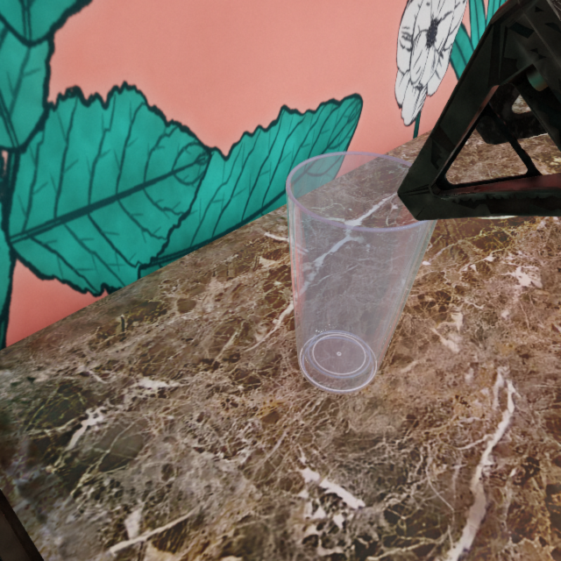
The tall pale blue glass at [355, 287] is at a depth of 26.0 centimeters.
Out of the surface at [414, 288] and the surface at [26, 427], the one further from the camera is the surface at [414, 288].
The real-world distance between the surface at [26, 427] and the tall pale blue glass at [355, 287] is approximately 21.9 centimeters.
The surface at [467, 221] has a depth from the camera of 50.4 centimeters.
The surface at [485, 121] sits 25.4 centimeters from the camera.
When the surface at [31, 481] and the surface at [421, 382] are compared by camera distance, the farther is the surface at [421, 382].
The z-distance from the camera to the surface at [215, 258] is 44.7 centimeters.
